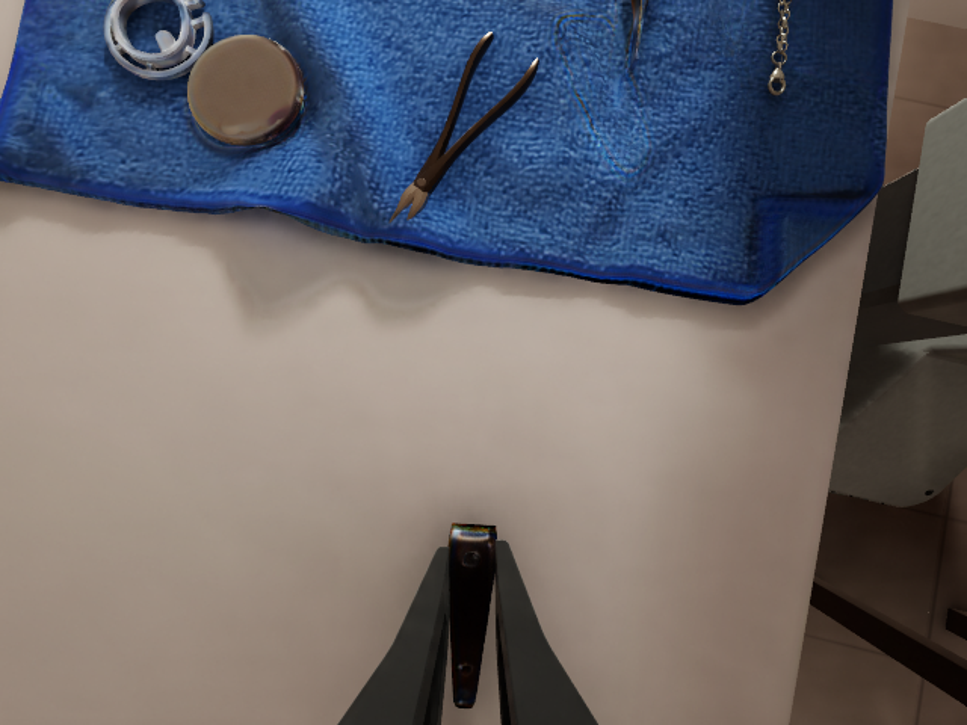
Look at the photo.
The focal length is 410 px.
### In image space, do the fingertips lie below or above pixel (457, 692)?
above

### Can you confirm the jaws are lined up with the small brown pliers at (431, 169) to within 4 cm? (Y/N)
N

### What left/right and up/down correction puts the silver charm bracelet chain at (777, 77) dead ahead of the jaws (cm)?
right: 10.7 cm, up: 12.0 cm

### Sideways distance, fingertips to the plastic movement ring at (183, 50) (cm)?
left: 10.5 cm

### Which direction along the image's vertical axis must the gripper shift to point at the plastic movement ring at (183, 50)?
up

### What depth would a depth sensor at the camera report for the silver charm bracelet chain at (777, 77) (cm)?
14.3 cm

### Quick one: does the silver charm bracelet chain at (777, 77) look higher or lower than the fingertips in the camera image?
higher

